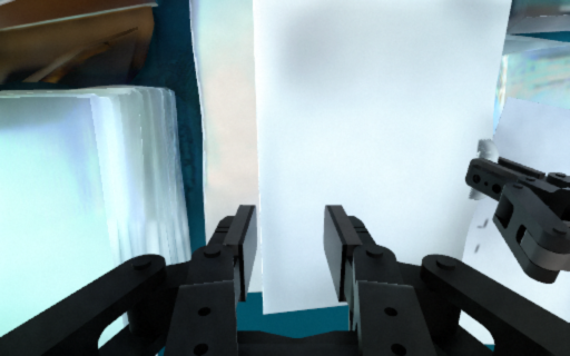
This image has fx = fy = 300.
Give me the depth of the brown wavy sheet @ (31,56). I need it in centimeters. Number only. 28.9
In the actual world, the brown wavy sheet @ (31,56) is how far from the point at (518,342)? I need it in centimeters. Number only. 40.0
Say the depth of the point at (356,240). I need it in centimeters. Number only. 9.8
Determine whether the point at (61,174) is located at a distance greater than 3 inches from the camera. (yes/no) yes
